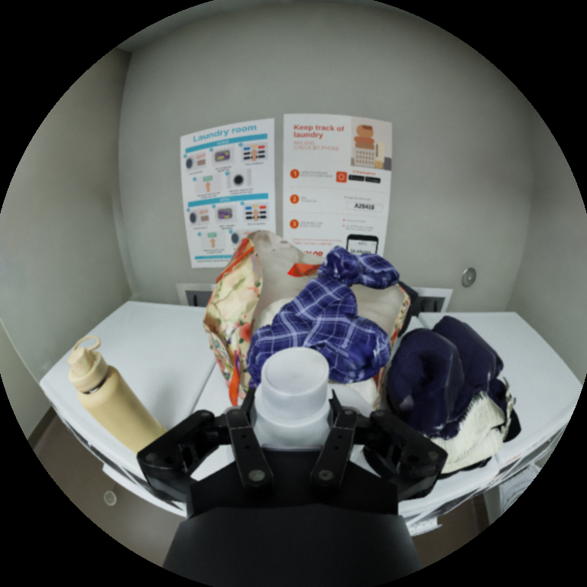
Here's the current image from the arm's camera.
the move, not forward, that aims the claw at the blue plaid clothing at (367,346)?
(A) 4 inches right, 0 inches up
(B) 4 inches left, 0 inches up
A
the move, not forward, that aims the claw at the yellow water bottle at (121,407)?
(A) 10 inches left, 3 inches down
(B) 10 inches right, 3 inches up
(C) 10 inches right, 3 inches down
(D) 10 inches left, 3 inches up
A
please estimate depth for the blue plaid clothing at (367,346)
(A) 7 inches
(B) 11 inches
B
